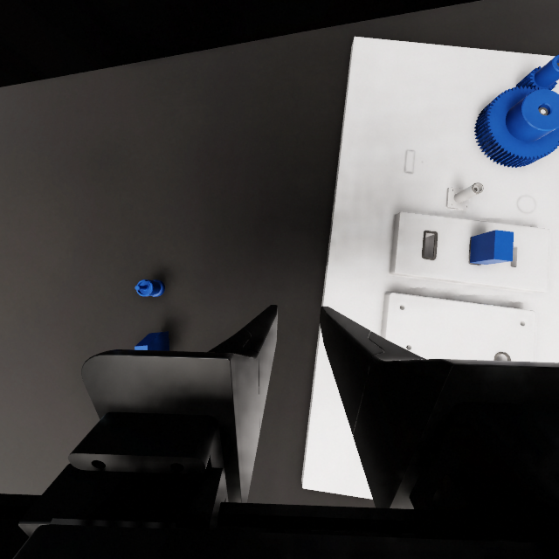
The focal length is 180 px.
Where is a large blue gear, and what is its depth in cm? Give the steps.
Location: (514, 139)
Opposite edges: (516, 86), (516, 167)
Apparent size = 167 - 86 = 81 px
Actual size ≈ 6.4 cm
Distance from the camera = focal length · actual size / apparent size = 180 · 6.4 / 81 = 14.2 cm
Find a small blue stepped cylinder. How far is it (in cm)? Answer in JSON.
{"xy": [155, 286], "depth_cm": 14.6}
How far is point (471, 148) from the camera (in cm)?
15.7
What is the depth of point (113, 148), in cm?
16.8
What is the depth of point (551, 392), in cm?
3.5
